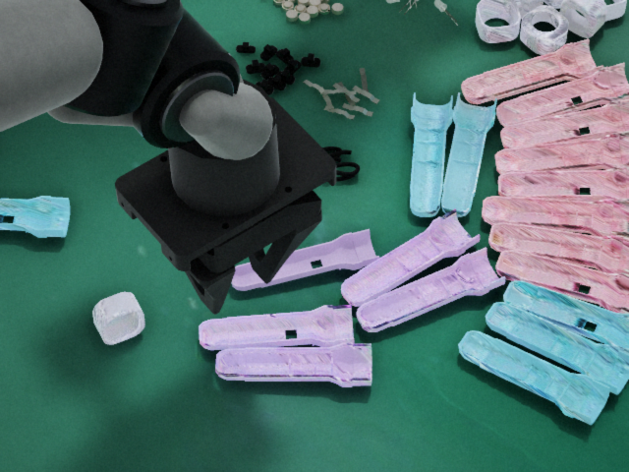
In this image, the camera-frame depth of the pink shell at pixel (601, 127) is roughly 4.7 ft.
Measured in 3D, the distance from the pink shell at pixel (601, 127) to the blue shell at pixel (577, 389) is 0.6 ft.
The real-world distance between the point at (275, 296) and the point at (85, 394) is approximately 0.4 ft.
